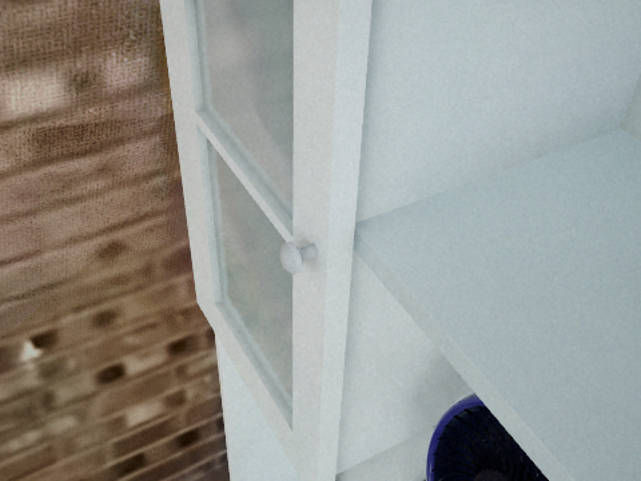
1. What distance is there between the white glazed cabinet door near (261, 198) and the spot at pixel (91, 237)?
approx 432 millimeters
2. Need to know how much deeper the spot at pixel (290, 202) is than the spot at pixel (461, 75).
My estimate is 80 millimeters.
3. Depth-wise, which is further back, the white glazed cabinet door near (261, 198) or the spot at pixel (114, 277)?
The spot at pixel (114, 277), it's more distant.
